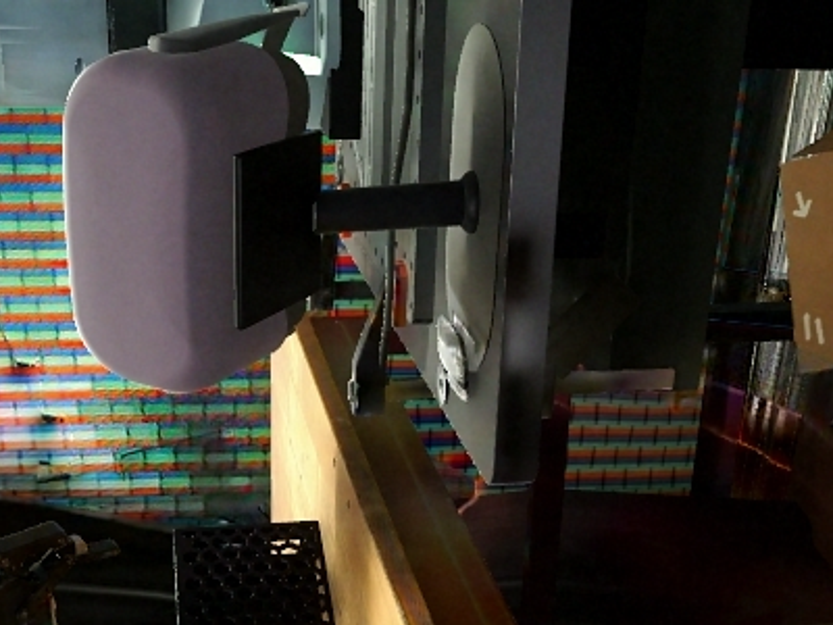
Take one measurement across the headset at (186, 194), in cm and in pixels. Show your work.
True size ≈ 16.8 cm
Edge pixels: (186, 29), (186, 393)
Apparent size = 393 - 29 = 364 px
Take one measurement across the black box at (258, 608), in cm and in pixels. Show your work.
True size ≈ 13.6 cm
Edge pixels: (177, 613), (333, 604)
Apparent size = √((333 - 177)² + (613 - 604)²) = 156 px
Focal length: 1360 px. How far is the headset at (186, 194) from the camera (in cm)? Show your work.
Distance = focal length × true size / apparent size = 1360 × 16.8 / 364 = 62.8 cm
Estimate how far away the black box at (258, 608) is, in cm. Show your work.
Distance = focal length × true size / apparent size = 1360 × 13.6 / 156 = 118.6 cm
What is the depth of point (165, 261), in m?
0.62
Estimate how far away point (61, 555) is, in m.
1.14
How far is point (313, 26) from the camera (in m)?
0.86
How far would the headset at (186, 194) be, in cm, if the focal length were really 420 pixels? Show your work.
Distance = focal length × true size / apparent size = 420 × 16.8 / 364 = 19.4 cm
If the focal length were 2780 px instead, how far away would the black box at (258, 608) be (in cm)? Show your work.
Distance = focal length × true size / apparent size = 2780 × 13.6 / 156 = 242.4 cm
